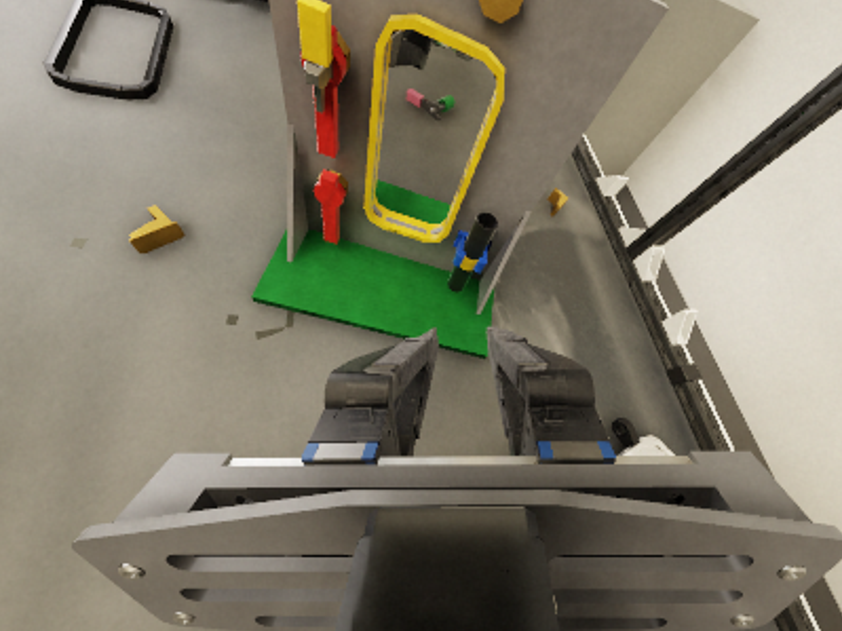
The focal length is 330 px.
The gap from the gripper tips to the lever seen at <330, 140> is around 149 millimetres.
The lateral shift required before the jaws line up with the yellow flat block seen at <321, 13> is 61 millimetres to the left.
From the lens, the gasket seen at <55, 64> is about 291 millimetres away.
